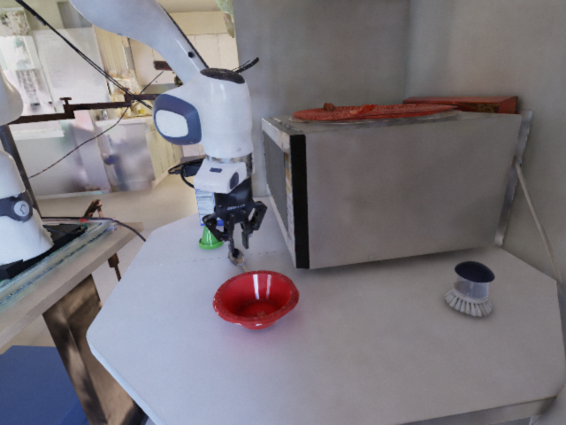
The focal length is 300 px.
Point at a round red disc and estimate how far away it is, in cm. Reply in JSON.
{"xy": [304, 116], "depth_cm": 72.4}
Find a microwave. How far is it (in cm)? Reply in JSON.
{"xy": [431, 187], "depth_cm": 60.0}
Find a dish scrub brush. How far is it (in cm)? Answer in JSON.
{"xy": [470, 291], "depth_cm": 50.4}
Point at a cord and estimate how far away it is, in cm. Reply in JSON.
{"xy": [516, 164], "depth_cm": 62.9}
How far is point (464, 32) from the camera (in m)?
0.77
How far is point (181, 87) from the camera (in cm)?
49.2
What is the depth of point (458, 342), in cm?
46.1
